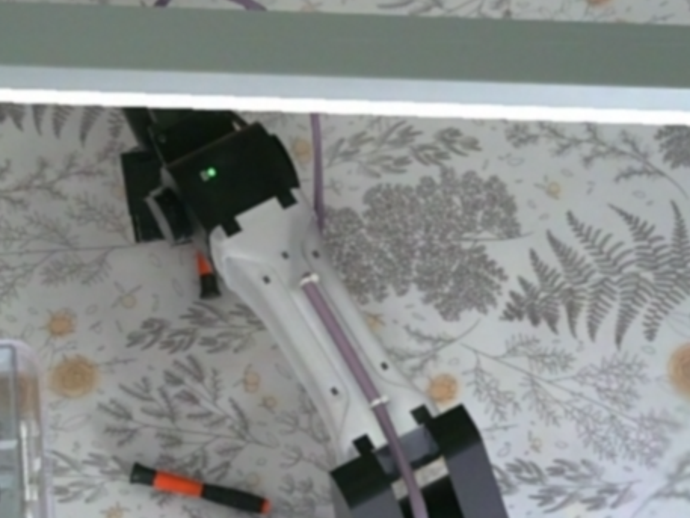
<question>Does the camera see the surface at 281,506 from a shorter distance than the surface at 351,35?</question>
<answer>Nope.</answer>
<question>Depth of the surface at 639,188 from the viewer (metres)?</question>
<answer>2.81 m.</answer>
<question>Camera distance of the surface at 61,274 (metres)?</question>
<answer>2.76 m.</answer>
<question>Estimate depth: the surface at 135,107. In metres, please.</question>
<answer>2.54 m.</answer>
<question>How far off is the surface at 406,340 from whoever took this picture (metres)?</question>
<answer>2.77 m.</answer>
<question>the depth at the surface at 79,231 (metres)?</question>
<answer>2.77 m.</answer>
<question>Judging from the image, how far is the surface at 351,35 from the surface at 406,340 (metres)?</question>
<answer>1.00 m.</answer>
